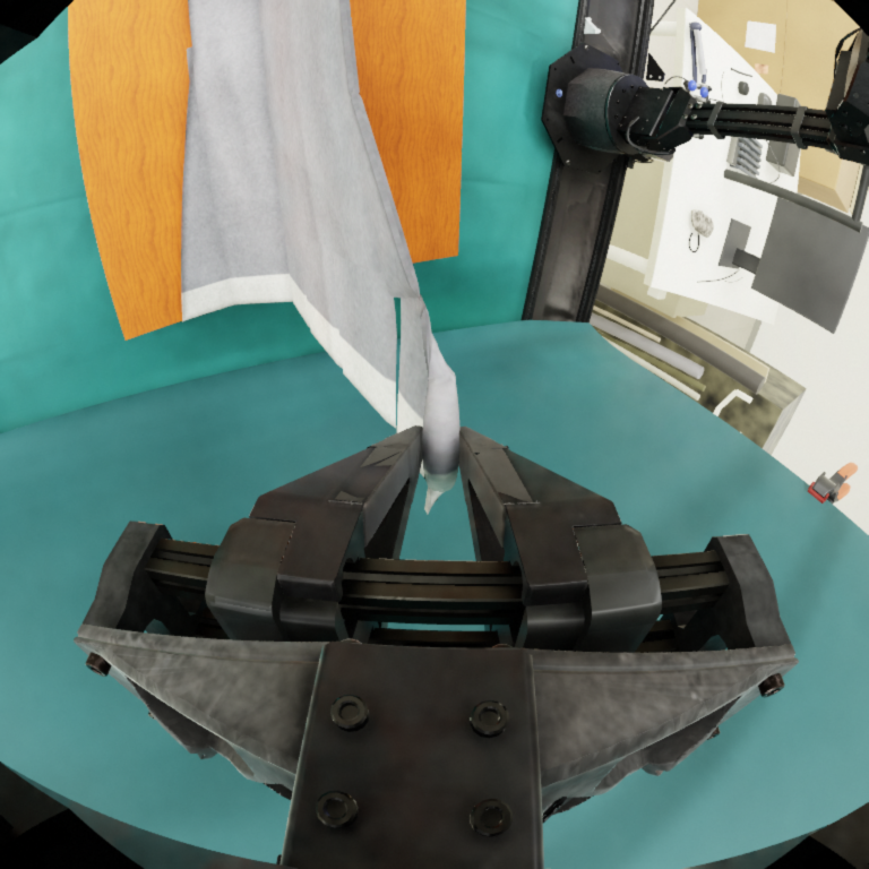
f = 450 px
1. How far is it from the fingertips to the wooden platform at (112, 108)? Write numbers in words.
Thirty-seven centimetres
